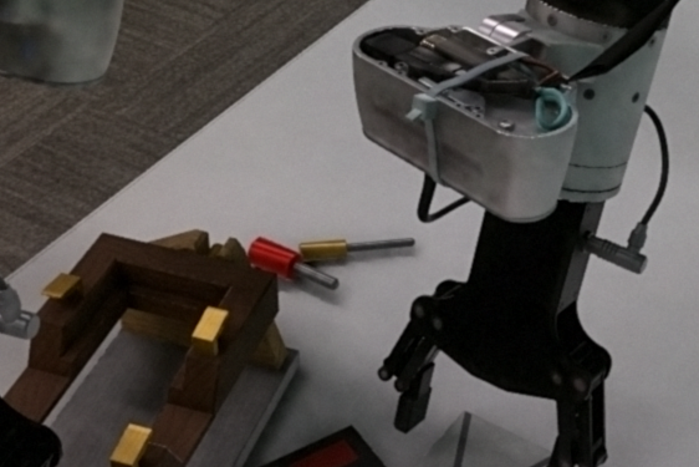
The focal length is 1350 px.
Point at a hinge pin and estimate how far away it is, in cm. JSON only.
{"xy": [317, 252], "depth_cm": 74.9}
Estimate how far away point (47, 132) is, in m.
2.099
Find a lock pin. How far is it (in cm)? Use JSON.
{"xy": [264, 255], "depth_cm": 73.5}
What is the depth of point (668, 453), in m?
0.660
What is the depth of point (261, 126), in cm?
85.3
